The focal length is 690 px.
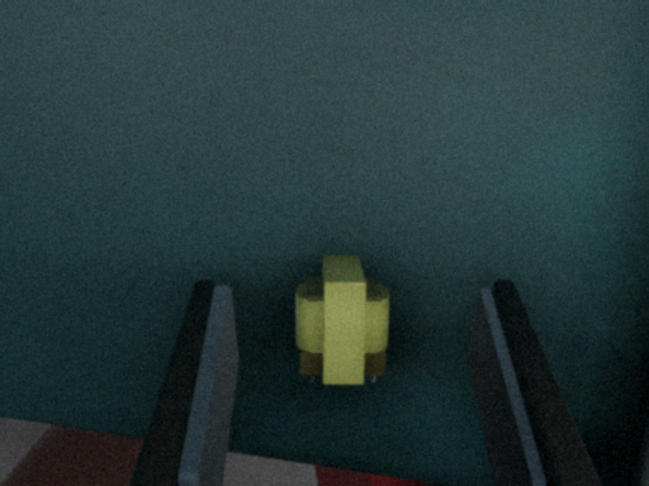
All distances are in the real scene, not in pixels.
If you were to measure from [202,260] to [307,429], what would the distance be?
0.047m

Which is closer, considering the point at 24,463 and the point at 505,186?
the point at 505,186

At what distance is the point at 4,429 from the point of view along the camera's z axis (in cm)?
91.0

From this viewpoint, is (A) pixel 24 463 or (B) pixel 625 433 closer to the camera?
(B) pixel 625 433

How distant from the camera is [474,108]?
14.8 centimetres

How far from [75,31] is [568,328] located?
0.126 metres

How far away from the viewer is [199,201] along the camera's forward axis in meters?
0.151

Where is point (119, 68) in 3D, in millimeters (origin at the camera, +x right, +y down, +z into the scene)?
(-43, -37, 146)

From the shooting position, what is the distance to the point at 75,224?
0.152 meters

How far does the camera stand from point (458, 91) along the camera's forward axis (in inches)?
5.81

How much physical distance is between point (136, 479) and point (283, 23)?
0.309 ft

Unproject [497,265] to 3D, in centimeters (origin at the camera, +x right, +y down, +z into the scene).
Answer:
(3.9, 0.5, 15.5)

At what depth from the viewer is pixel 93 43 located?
0.475ft

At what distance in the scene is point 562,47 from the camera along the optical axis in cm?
14.6

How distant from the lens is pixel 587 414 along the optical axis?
0.531ft

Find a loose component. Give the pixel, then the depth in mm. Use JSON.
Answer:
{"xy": [331, 330], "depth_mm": 131}

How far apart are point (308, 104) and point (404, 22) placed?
0.087 feet
